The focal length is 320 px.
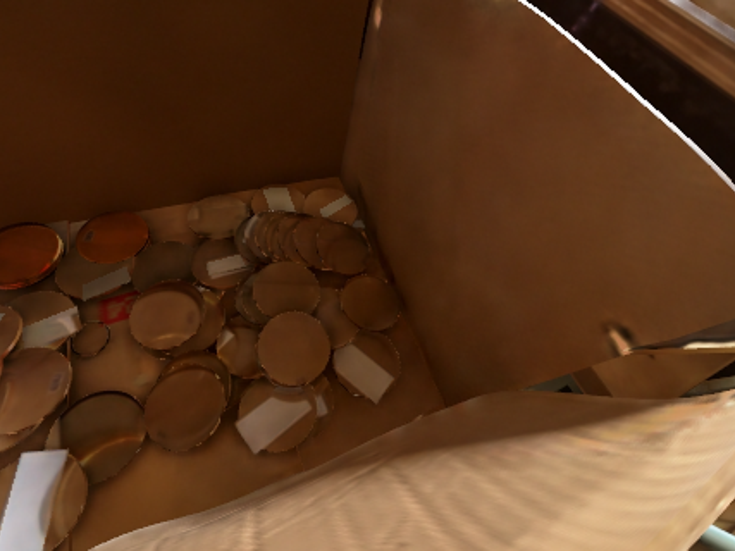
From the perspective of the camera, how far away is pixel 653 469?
3.20 inches

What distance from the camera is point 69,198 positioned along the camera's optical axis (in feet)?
0.72

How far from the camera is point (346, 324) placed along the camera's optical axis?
241 millimetres

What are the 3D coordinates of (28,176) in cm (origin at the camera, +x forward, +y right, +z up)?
(19.7, -23.4, 6.8)

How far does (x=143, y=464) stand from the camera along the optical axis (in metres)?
0.18

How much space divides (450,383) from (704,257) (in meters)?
0.15

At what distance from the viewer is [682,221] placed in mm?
112

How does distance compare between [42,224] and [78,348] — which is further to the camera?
[42,224]

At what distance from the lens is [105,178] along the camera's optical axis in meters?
0.22

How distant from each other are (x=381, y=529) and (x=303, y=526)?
2.4 centimetres

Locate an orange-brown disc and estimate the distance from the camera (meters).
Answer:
(100, 235), 0.226 meters

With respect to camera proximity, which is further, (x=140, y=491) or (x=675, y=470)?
(x=140, y=491)

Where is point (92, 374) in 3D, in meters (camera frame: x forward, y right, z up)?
(0.190, -0.180, -0.064)

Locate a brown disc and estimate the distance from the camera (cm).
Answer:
(35,310), 19.2 cm

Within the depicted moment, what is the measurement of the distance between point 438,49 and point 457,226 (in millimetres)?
96

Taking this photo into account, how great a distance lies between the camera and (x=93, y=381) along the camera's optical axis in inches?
7.43

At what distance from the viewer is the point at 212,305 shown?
8.53 inches
